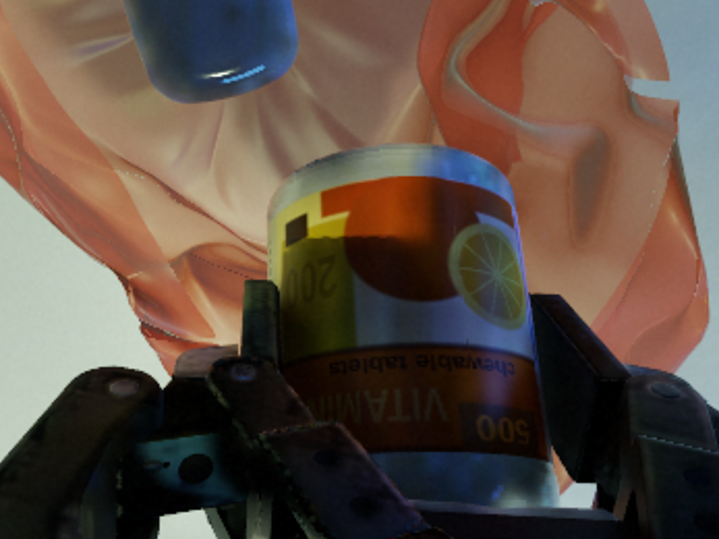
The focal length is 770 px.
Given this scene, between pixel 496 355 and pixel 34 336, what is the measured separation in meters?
0.222

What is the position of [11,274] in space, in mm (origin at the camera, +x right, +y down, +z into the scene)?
(-139, 2, 292)

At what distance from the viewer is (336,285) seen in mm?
147

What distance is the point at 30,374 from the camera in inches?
12.05

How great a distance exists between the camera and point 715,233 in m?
0.344

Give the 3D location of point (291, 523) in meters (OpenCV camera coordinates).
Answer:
(-0.009, 0.033, 0.101)

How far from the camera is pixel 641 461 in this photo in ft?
0.347

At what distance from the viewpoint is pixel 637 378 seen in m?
0.135

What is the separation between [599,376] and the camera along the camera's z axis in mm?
140

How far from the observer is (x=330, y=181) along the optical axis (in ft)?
0.511

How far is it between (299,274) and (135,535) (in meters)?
0.059

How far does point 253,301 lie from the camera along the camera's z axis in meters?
0.152

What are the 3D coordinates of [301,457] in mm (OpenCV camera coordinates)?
(-7, 23, 96)

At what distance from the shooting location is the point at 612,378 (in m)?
0.139

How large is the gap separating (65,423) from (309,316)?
2.24 inches
